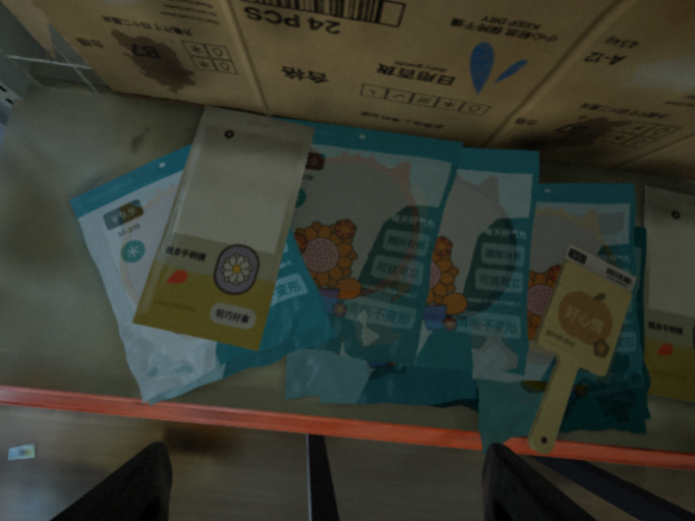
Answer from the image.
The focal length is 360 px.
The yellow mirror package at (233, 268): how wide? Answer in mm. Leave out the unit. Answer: 115
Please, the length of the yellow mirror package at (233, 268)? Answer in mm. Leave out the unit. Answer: 227
